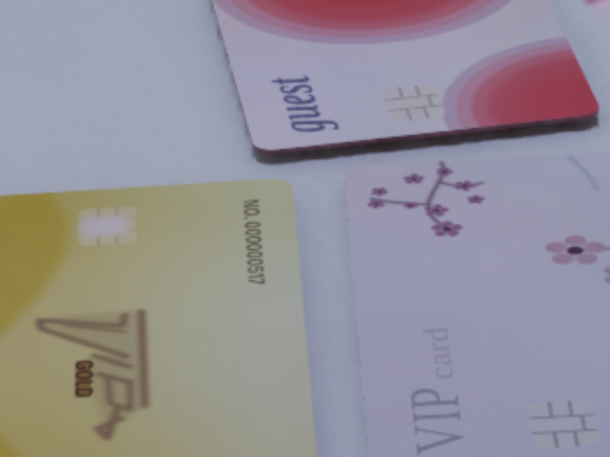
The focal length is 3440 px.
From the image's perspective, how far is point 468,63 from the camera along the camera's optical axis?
54.8cm

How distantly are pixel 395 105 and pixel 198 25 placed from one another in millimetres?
48

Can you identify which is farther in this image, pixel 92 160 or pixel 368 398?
pixel 92 160

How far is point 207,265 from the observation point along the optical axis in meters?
0.50

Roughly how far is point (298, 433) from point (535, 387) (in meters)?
0.03

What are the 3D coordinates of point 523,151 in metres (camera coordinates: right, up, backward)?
(0.033, 0.012, -0.527)

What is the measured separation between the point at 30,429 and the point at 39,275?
41 mm

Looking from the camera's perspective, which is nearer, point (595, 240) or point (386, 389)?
point (386, 389)

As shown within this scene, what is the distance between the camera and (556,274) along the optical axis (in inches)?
19.26

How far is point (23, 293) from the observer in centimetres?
49.2

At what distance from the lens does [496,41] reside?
0.55 metres

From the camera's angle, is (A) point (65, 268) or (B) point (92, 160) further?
(B) point (92, 160)

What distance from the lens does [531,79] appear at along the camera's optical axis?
0.54 metres

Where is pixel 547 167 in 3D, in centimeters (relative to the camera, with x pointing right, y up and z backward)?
(3.6, 0.9, -51.7)

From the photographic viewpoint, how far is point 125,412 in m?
0.46

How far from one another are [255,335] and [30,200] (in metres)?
0.05

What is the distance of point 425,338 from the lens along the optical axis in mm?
476
